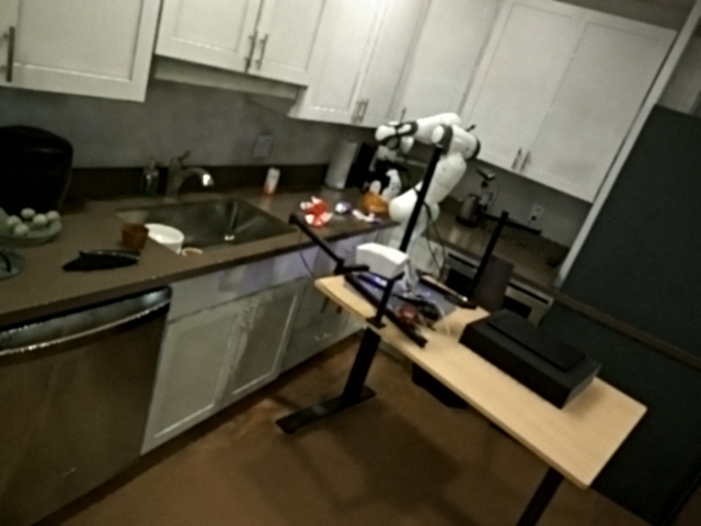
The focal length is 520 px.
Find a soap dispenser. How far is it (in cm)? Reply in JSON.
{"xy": [147, 190], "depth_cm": 214.8}
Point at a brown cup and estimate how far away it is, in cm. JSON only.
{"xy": [130, 233], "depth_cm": 168.2}
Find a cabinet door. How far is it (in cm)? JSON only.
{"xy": [198, 341], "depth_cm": 197.1}
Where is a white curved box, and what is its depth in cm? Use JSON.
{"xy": [380, 262], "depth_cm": 179.4}
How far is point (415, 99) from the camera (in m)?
3.14
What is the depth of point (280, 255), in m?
2.19
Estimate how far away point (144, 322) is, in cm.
159.6
